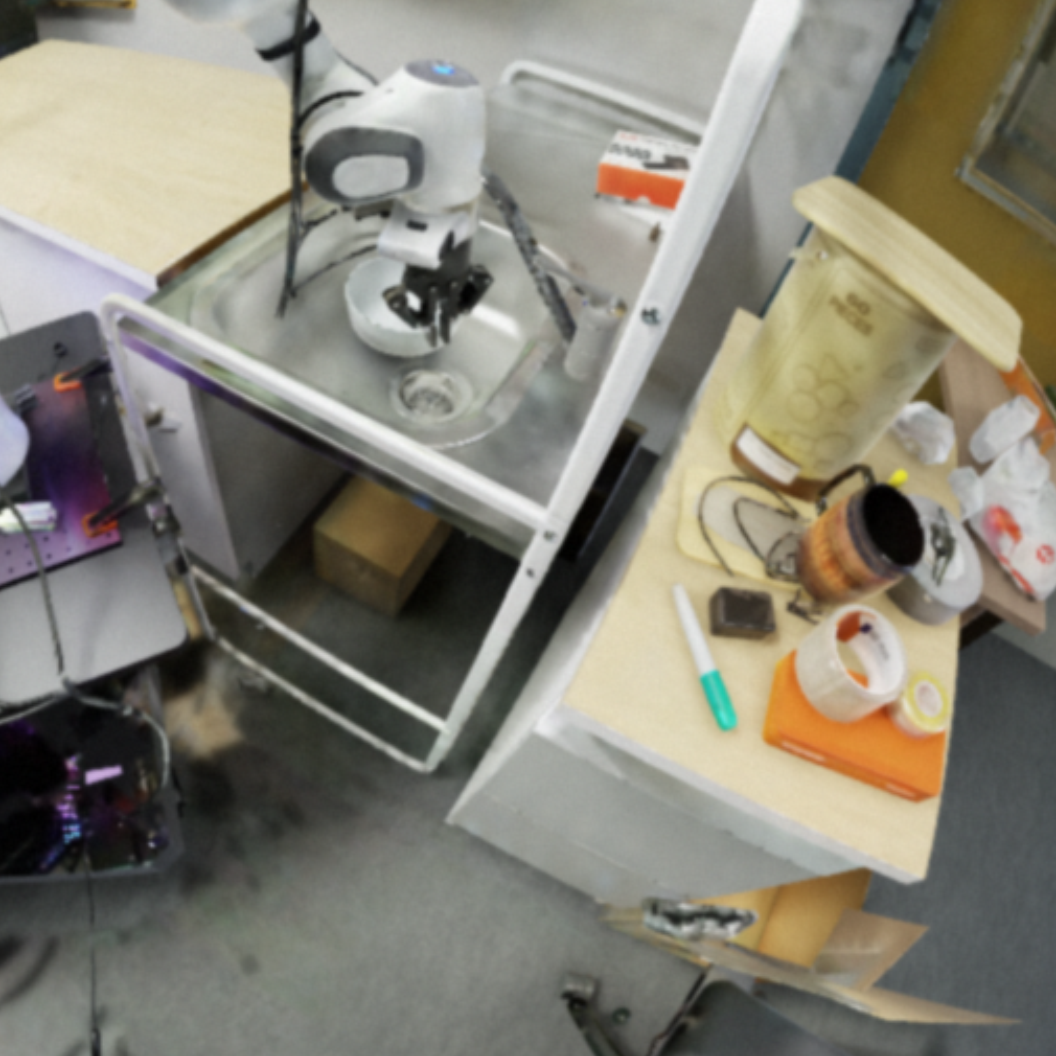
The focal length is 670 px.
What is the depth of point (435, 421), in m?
0.870
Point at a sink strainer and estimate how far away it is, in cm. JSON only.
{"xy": [425, 402], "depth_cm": 92.5}
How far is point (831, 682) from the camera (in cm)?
46.2
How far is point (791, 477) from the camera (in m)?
0.638
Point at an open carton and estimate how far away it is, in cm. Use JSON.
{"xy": [845, 962], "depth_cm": 67.7}
